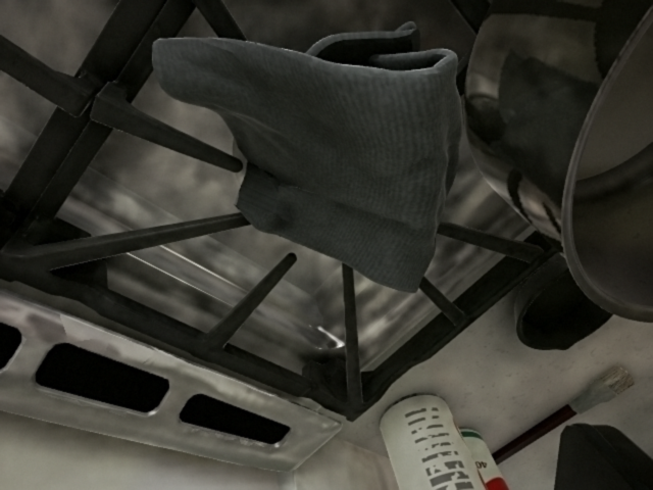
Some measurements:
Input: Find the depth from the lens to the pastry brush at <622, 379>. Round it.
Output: 48 centimetres
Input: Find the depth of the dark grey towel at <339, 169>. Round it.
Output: 19 centimetres
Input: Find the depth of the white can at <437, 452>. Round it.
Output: 39 centimetres
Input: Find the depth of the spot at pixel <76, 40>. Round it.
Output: 25 centimetres
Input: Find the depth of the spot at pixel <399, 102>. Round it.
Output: 15 centimetres
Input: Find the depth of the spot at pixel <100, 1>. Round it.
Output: 24 centimetres
